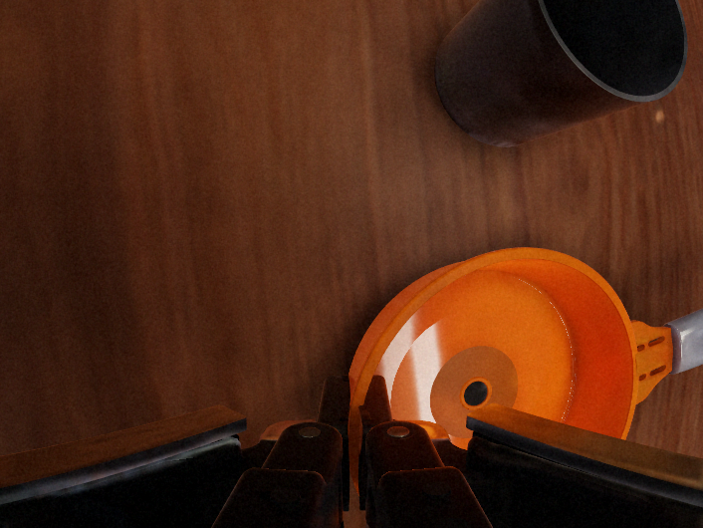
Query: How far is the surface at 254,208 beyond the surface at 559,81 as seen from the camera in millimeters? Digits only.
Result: 47
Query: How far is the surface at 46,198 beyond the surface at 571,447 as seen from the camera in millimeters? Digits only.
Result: 55
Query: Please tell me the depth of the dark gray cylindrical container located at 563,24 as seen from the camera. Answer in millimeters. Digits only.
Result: 118
